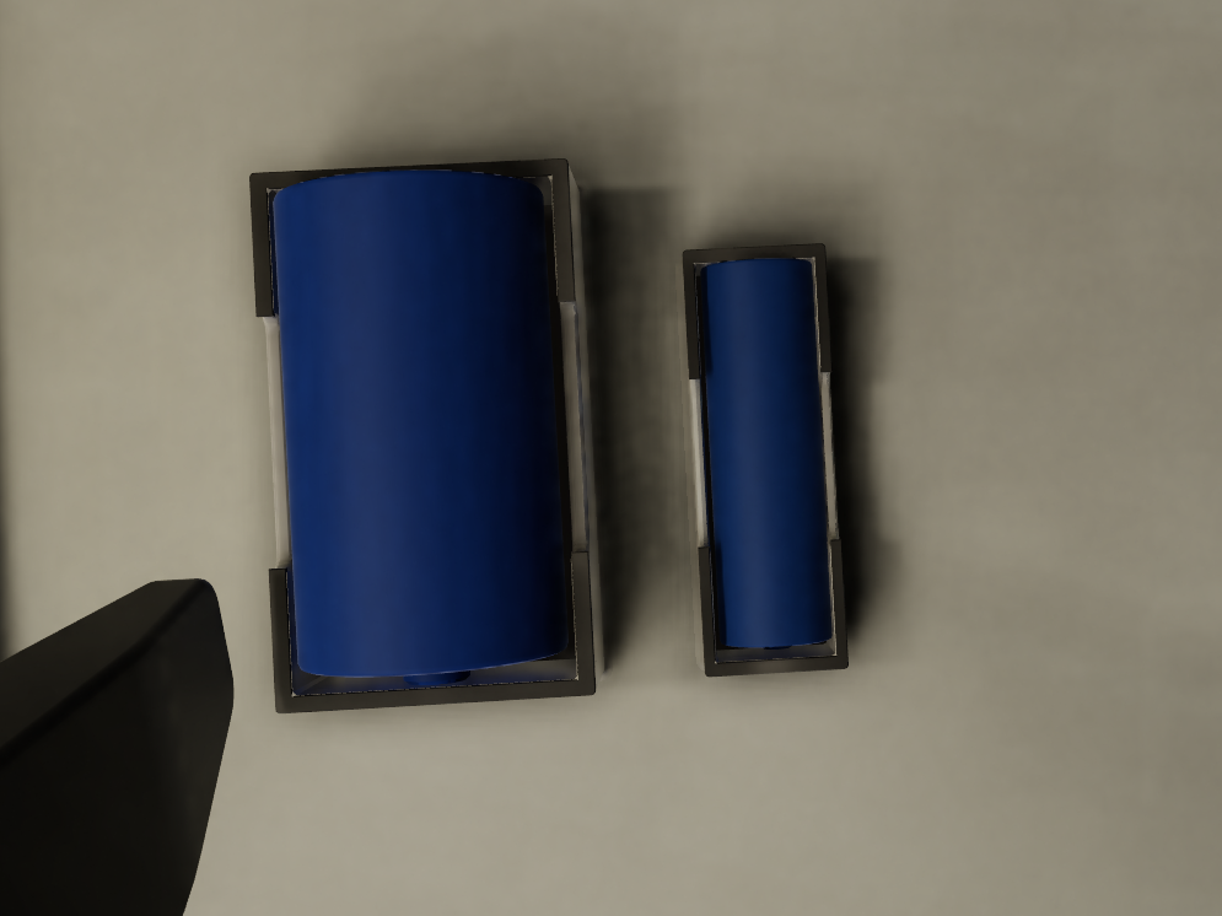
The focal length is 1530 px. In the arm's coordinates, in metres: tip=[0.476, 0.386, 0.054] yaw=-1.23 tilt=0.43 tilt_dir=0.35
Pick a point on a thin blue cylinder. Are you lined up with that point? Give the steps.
Thin blue cylinder: pixel (778, 421)
Where the gripper would land: (768, 552)
Offset right in the image: about 0.003 m
Offset up in the image: about 0.016 m
Image right, in the arm's axes = (cos(yaw), sin(yaw)) = (cos(-1.23), sin(-1.23)) = (0.334, -0.942)
Image up, in the arm's axes = (-sin(yaw), cos(yaw)) = (0.942, 0.334)
Move = offset right * image right + offset up * image up = 0.003 * (0.334, -0.942) + 0.016 * (0.942, 0.334) = (0.016, 0.003) m
Goal = tip + move = (0.476, 0.386) + (0.016, 0.003) = (0.492, 0.389) m
Length of the move = sqrt(0.016^2 + 0.003^2) = 0.016 m
Lined up (within 0.02 m)? 0.016 < 0.02, so yes
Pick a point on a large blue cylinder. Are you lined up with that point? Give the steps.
Large blue cylinder: pixel (413, 329)
Where the gripper would land: (768, 552)
Offset right in the image: about -0.040 m
Offset up in the image: about 0.028 m
Image right, in the arm's axes = (cos(yaw), sin(yaw)) = (cos(-1.23), sin(-1.23)) = (0.334, -0.942)
Image up, in the arm's axes = (-sin(yaw), cos(yaw)) = (0.942, 0.334)
Move = offset right * image right + offset up * image up = -0.040 * (0.334, -0.942) + 0.028 * (0.942, 0.334) = (0.013, 0.047) m
Goal = tip + move = (0.476, 0.386) + (0.013, 0.047) = (0.489, 0.433) m
Length of the move = sqrt(0.013^2 + 0.047^2) = 0.049 m
Lined up (within 0.02 m)? 0.049 >= 0.02, so no
